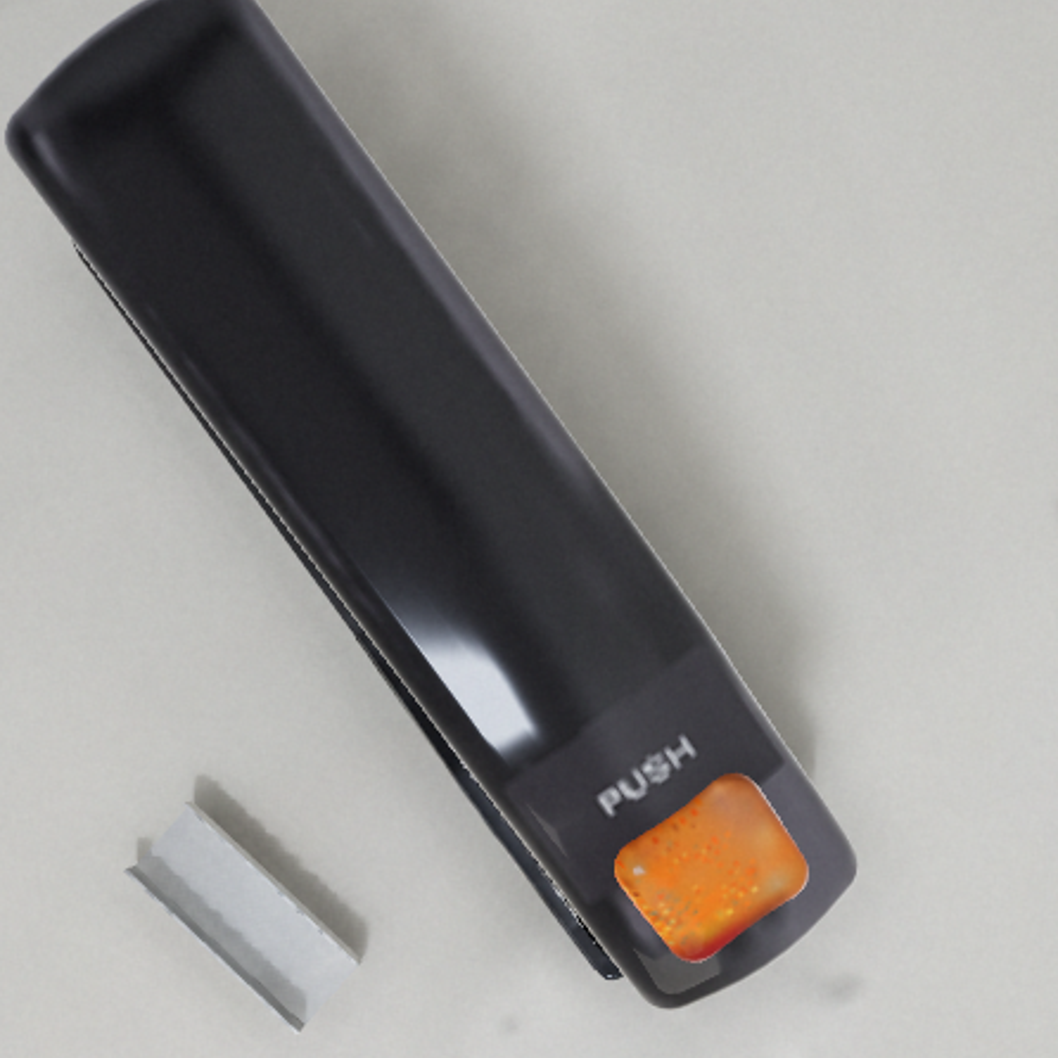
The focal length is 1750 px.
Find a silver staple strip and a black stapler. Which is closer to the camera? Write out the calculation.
Silver staple strip: at (202, 881), depth ≈ 24.0 cm
Black stapler: at (508, 620), depth ≈ 17.8 cm
Depths: 17.8 < 24.0
Closer to the camera: black stapler
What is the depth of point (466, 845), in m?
0.24
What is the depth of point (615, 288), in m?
0.24
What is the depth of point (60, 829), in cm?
24.4
